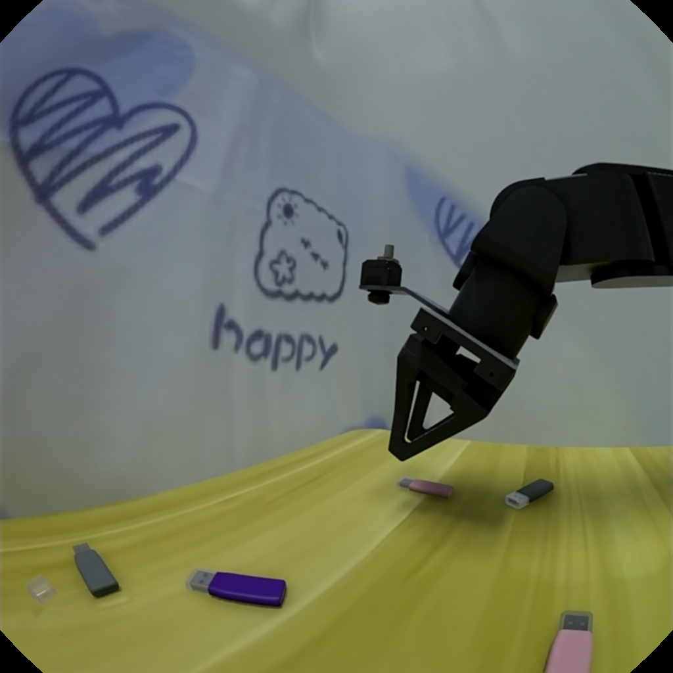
Prompt: checking depth order, the pink usb drive seen at (438,487) or the grey usb drive seen at (97,575) nearer the camera?
Response: grey usb drive

Prompt: checking depth order, the purple usb drive seen at (244,583) or the spot at pixel (470,389) nearer the camera?
Response: purple usb drive seen at (244,583)

Prompt: checking depth order, the spot at pixel (521,268) or the spot at pixel (450,392) nearer the camera?
Response: spot at pixel (521,268)

Prompt: 90 mm — is the spot at pixel (593,271) closer than that to the camera? Write 1 for yes and 0 for no.
Response: 0

Prompt: The spot at pixel (615,204) — depth, in mm? Just the number.
Response: 114

Prompt: Say how far the purple usb drive seen at (244,583) is from the pink usb drive seen at (438,487). [mm] Just the number.
Response: 184

Prompt: Say the depth of the spot at pixel (555,231). [mm] Just the number.
Response: 133

Prompt: Judge whether the spot at pixel (593,249) lies more than 60 mm away from the camera. Write 1 for yes and 0 for no.
Response: 1

